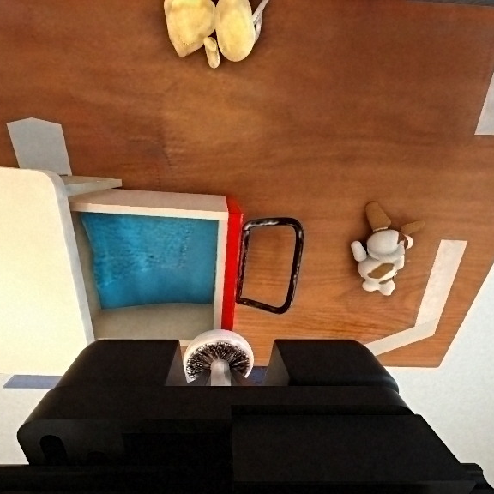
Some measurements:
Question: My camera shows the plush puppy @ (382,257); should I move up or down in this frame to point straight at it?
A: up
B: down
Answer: A

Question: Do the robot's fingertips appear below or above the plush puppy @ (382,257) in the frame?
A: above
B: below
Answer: B

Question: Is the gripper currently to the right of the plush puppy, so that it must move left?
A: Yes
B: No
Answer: B

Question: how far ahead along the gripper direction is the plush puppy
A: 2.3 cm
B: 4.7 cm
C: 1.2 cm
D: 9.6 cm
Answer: D

